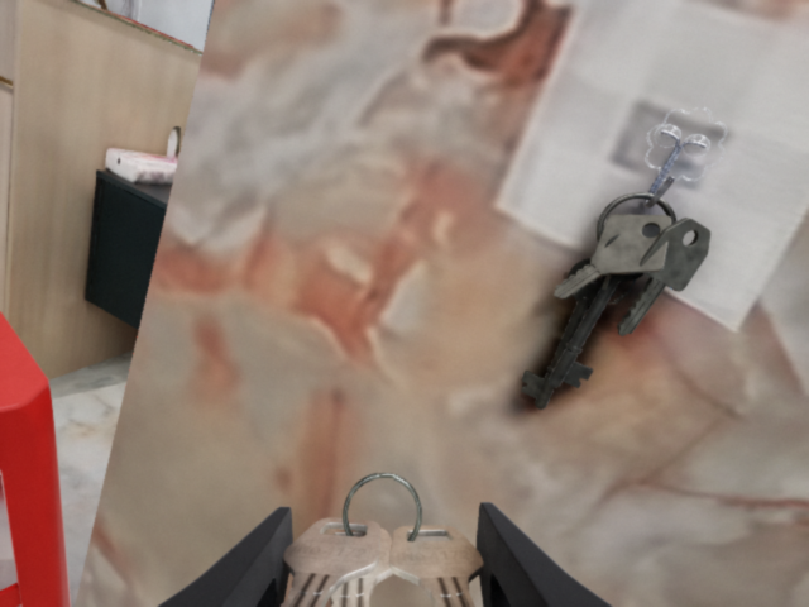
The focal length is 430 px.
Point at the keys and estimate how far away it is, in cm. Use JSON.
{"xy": [668, 251], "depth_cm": 14.9}
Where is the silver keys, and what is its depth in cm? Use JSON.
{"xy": [343, 572], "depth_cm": 9.0}
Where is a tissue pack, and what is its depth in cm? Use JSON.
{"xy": [129, 166], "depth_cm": 101.3}
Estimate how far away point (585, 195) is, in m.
0.169
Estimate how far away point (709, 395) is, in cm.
17.2
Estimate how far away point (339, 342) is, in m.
0.207
